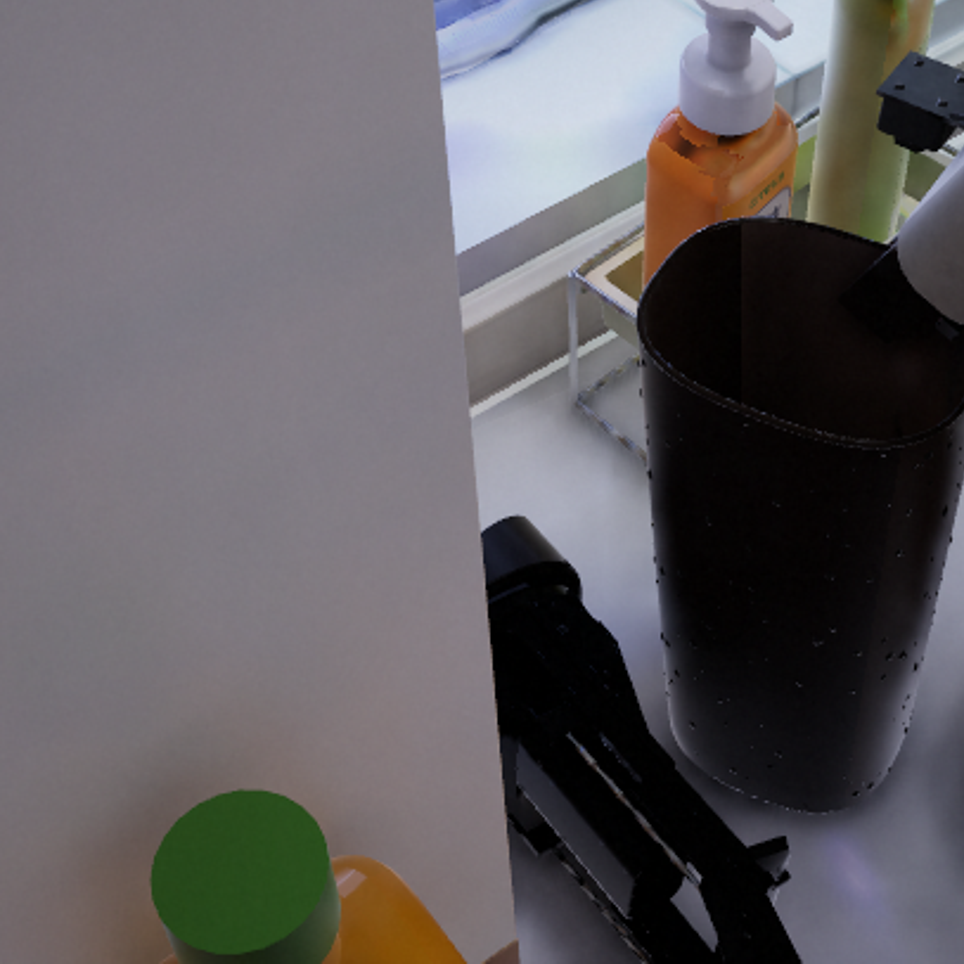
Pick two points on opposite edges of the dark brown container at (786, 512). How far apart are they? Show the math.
Actual size ≈ 11.7 cm
Opposite edges: (649, 481), (947, 549)
Apparent size = √((947 − 649)² + (549 − 481)²) = 306 px
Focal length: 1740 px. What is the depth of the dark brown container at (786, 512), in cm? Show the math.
Distance from the camera = focal length × actual size ÷ apparent size = 1740 × 11.7 ÷ 306 = 66.5 cm
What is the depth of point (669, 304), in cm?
66.0
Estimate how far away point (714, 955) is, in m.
0.717
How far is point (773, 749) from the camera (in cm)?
74.1
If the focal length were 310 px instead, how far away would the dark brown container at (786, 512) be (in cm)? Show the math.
Distance from the camera = focal length × actual size ÷ apparent size = 310 × 11.7 ÷ 306 = 11.9 cm
